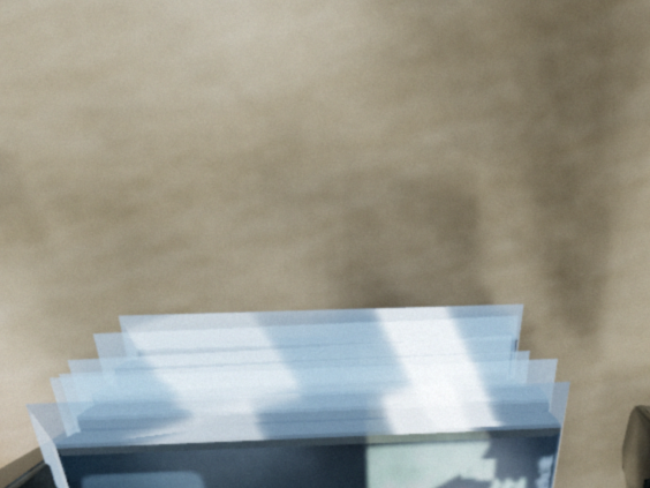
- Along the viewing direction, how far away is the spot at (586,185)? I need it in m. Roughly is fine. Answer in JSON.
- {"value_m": 0.09}
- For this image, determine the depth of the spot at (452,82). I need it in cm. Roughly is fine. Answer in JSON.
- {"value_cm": 8}
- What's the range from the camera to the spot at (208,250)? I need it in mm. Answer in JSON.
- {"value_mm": 98}
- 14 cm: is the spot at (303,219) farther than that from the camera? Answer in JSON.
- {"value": false}
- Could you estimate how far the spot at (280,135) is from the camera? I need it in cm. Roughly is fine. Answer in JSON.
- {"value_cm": 9}
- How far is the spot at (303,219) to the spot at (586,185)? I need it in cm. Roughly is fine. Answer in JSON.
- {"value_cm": 5}
